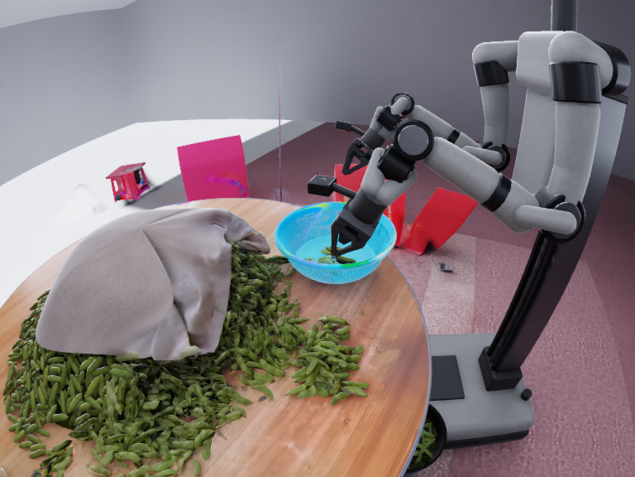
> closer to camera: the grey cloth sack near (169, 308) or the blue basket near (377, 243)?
the grey cloth sack
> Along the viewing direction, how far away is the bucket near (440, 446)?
Its depth is about 27.4in.
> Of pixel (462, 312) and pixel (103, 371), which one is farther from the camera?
Pixel (462, 312) is the more distant one.
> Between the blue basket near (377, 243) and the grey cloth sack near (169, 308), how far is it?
It comes to 20.7in.
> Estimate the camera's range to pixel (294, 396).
Somewhere near 19.0in.
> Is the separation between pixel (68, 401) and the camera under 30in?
Yes
